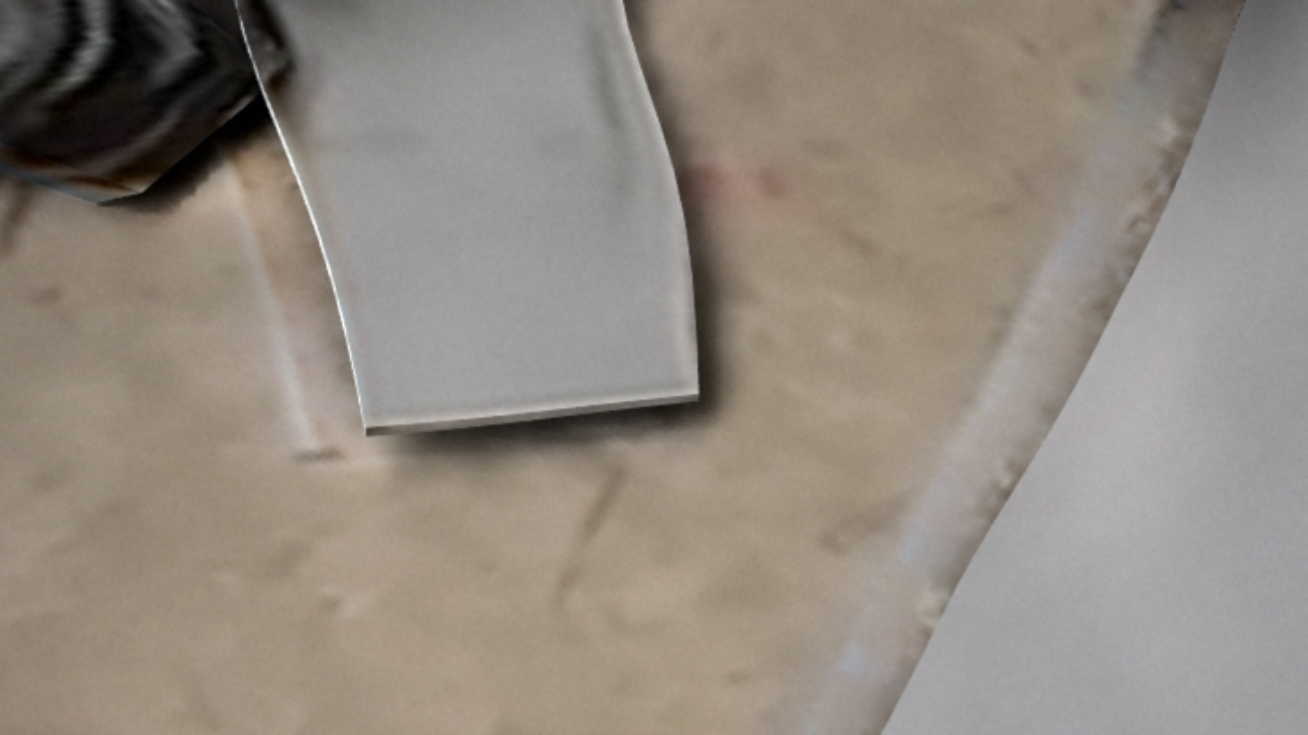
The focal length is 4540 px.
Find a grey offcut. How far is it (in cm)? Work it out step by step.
Location: (534, 195)
Opposite edges: (310, 219), (674, 176)
Span in the image = √((674 − 310)² + (219 − 176)²) = 367 px
Physical span ≈ 10.1 cm
Distance from the camera = focal length × physical span ÷ span in the image = 4540 × 10.1 ÷ 367 = 124.9 cm
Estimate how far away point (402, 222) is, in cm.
124.0
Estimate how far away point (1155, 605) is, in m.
1.169
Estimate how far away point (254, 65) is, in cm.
127.0
